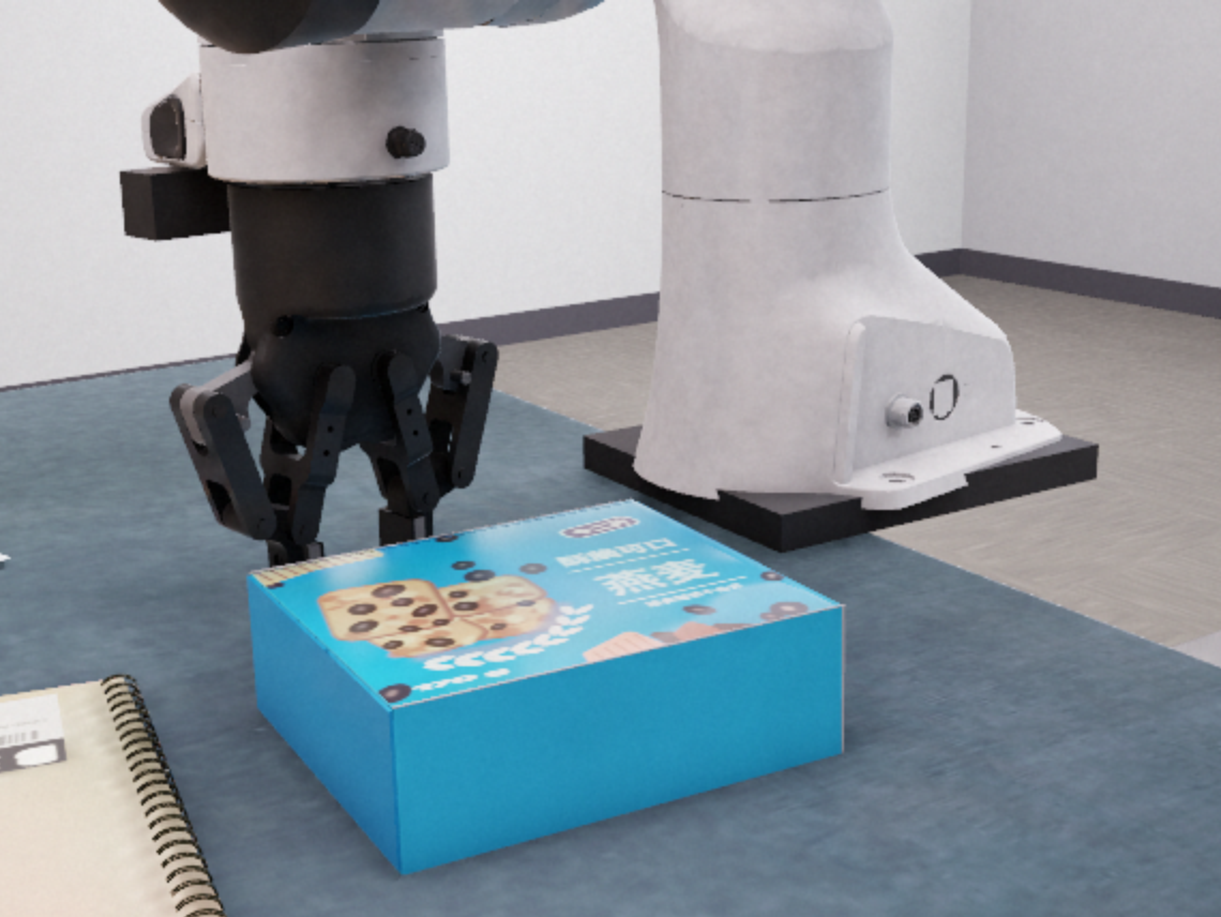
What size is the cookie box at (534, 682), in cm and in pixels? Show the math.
Physical size ≈ 19.4 cm
Opposite edges: (278, 732), (843, 623)
Size in pixels = √((843 - 278)² + (732 - 623)²) = 575 px
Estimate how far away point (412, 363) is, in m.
0.630
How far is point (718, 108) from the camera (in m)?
0.763
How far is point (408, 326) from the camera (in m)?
0.636
